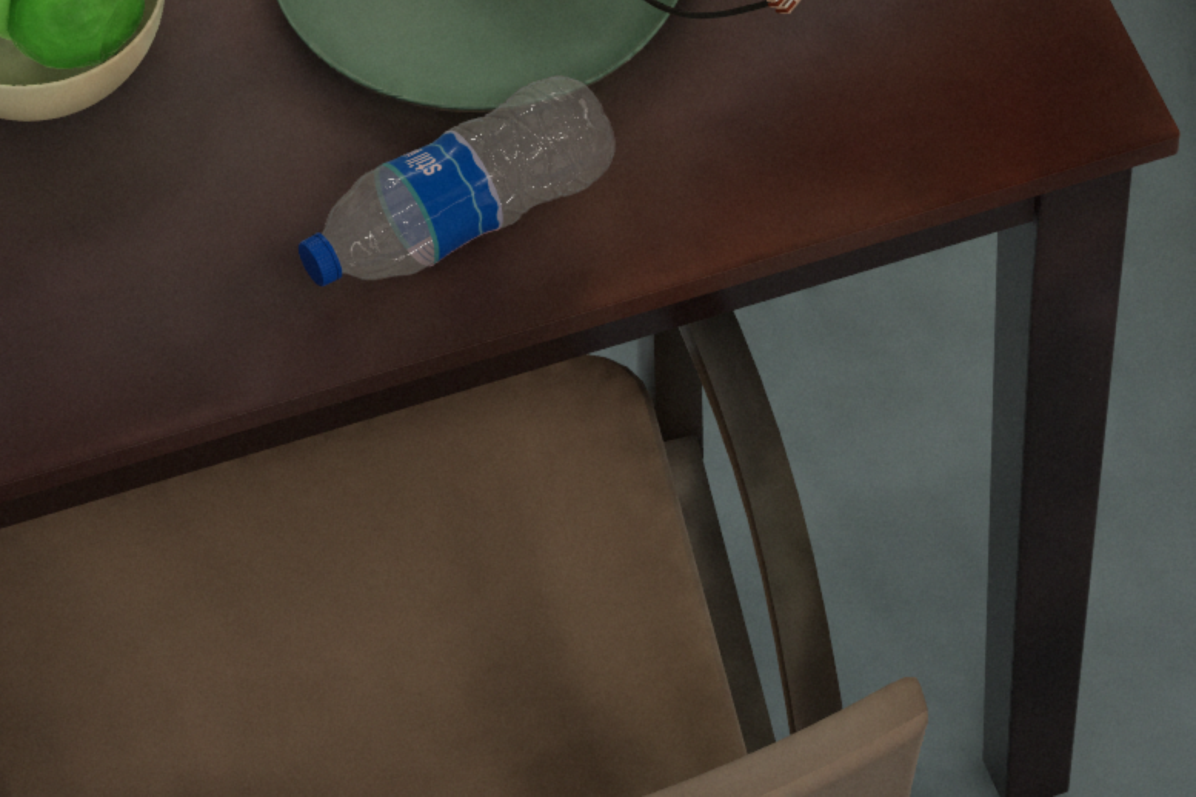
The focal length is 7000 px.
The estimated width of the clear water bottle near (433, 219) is 0.06 metres.
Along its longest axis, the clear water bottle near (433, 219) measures 0.18 metres.
